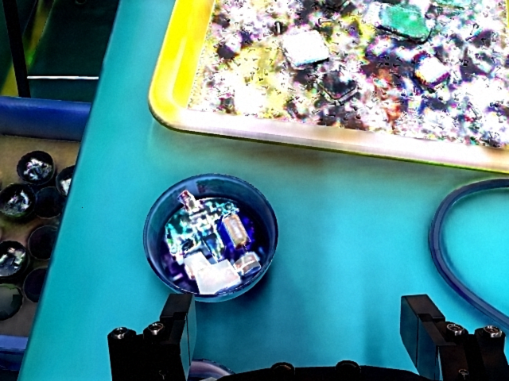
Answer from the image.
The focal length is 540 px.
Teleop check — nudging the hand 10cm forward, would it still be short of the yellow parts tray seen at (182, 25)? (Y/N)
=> Y.
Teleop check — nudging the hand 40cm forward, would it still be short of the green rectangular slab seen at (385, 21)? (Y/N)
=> N.
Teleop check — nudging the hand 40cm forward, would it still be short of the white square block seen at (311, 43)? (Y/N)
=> N.
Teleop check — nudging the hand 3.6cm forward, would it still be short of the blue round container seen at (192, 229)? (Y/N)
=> Y.
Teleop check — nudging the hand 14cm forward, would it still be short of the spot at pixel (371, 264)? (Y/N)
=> N.
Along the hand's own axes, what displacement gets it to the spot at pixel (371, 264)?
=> Right: 4.5cm, down: 1.7cm, forward: 8.7cm.
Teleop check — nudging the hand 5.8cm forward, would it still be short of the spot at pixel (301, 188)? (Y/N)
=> Y.
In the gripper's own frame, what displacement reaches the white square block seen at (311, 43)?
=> Right: 1.9cm, up: 9.5cm, forward: 16.8cm.
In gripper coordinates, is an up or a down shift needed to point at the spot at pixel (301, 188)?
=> Up.
